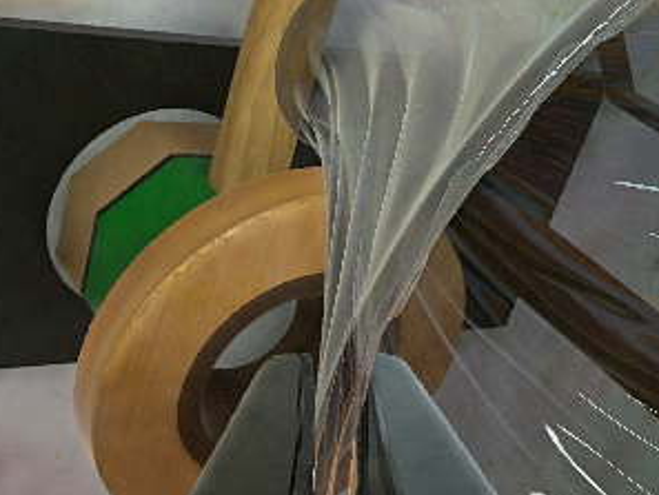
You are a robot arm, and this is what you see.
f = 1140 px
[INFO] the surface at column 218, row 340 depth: 25 centimetres
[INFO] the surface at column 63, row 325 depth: 33 centimetres
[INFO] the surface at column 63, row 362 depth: 34 centimetres
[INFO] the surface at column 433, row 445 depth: 9 centimetres
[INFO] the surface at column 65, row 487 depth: 38 centimetres
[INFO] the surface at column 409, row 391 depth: 10 centimetres
